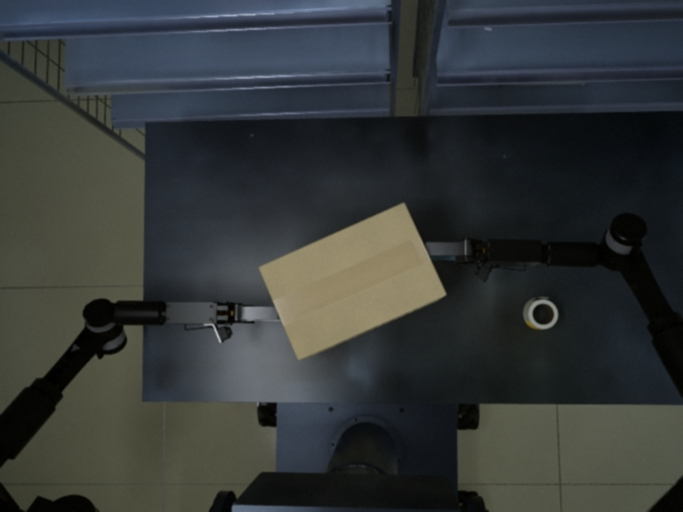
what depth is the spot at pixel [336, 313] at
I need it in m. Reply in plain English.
The camera's distance to the spot at pixel [336, 313] comes out to 1.27 metres.
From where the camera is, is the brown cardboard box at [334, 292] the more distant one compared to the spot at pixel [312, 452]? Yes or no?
No
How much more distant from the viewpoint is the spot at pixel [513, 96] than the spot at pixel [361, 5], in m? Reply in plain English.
How much farther the spot at pixel [513, 96] is than the spot at pixel [361, 5] from the camera: 0.53 metres.
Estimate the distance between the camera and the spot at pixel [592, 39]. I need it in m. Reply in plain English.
The camera's distance to the spot at pixel [592, 39] comes out to 1.50 metres.
